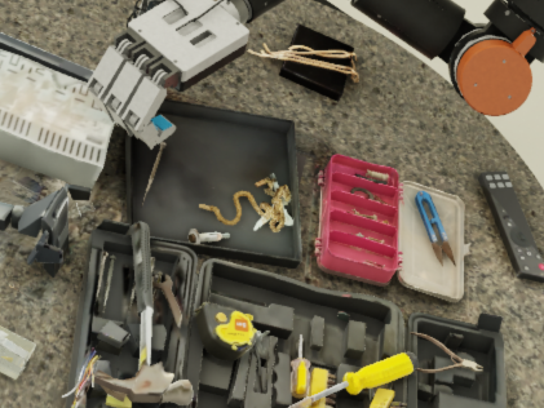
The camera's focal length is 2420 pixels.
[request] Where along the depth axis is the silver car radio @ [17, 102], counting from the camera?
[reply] Depth: 3.01 meters.
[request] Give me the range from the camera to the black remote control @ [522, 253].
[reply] 3.19 meters.
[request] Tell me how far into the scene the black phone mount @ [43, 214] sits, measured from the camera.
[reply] The black phone mount @ [43, 214] sits about 2.88 meters away.
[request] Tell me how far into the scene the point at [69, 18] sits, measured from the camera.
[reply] I'd estimate 3.19 meters.
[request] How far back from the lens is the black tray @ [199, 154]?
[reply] Approximately 3.13 meters.
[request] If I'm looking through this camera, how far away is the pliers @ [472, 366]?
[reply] About 3.03 meters from the camera.
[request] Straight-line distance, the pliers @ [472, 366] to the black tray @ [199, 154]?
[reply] Roughly 0.45 meters.
